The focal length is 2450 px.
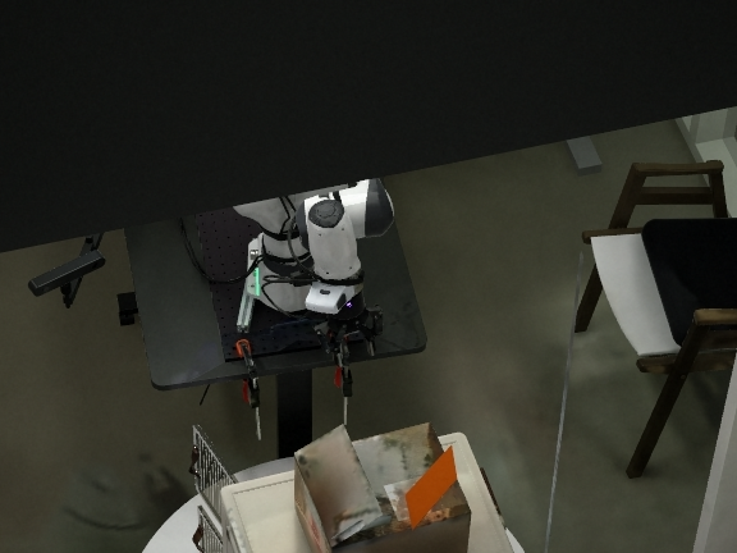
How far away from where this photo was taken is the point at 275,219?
16.811ft

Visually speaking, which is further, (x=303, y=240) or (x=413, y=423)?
(x=413, y=423)

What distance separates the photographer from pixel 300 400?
5.51 m

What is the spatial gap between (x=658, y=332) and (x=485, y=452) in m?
0.59

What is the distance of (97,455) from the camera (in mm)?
6418

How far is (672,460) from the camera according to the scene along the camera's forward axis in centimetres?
644.8

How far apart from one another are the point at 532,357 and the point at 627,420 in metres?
0.32

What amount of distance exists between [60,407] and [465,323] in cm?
112.5

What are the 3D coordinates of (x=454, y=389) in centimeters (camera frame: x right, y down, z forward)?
(23.2, 30.4, 658.1)

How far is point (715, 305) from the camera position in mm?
6149

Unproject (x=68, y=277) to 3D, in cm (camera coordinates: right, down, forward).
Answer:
(-63.3, 0.1, 517.3)

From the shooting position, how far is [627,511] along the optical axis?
6.34 m

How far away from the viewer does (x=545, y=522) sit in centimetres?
631.2

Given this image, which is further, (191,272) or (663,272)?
(663,272)

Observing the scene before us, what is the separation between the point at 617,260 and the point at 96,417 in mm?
1433

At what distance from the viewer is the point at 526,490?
6.38 metres

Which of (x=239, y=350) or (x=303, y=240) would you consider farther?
(x=239, y=350)
